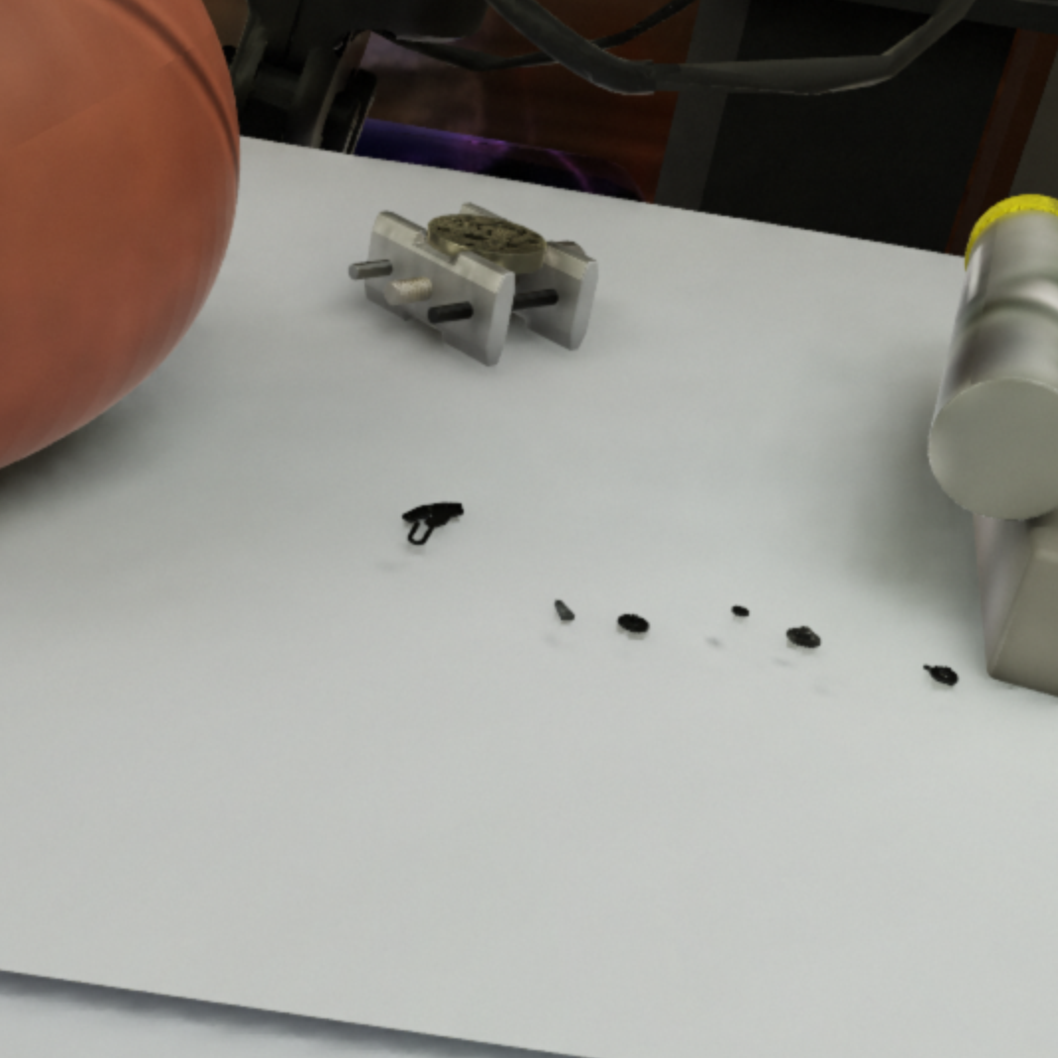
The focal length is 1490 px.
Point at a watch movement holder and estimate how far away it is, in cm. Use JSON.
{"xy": [446, 280], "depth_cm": 19.8}
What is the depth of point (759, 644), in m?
0.143
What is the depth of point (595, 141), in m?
1.356
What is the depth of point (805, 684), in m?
0.138
